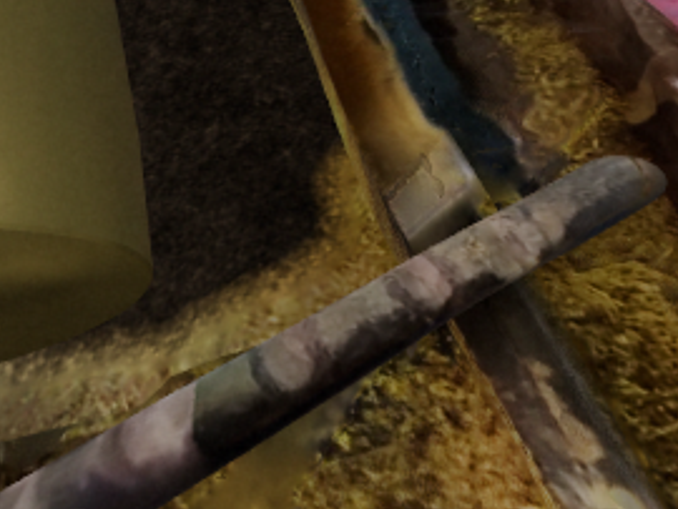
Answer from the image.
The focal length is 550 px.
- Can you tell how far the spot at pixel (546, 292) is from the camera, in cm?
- 32.0 centimeters, roughly.
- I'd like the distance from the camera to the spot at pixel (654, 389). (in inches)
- 12.2 inches from the camera.
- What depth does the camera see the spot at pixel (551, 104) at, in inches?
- 15.1 inches or so.
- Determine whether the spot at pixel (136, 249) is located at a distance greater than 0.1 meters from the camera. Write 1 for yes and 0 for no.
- 1
